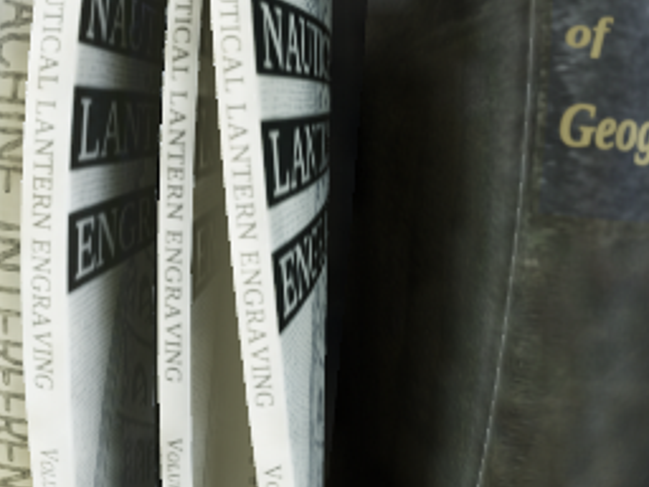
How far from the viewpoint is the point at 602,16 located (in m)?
0.092

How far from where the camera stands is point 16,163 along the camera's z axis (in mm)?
145

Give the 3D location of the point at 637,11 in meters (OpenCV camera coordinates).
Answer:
(0.050, -0.035, 0.090)

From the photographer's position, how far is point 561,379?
0.103m

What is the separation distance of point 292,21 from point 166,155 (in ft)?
0.110

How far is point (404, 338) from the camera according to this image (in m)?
0.180

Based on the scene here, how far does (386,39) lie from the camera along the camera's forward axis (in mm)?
226

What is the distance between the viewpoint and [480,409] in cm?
11.7

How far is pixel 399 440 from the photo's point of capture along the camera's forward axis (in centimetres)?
17.7

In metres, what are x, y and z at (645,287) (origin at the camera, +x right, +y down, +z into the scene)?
(0.052, 0.009, 0.098)

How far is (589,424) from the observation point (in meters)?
0.103

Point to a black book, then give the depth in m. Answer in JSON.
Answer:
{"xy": [495, 338], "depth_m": 0.114}

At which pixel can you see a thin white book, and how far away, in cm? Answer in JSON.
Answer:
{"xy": [285, 412], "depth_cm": 10.6}

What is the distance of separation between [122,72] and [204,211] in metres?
0.031
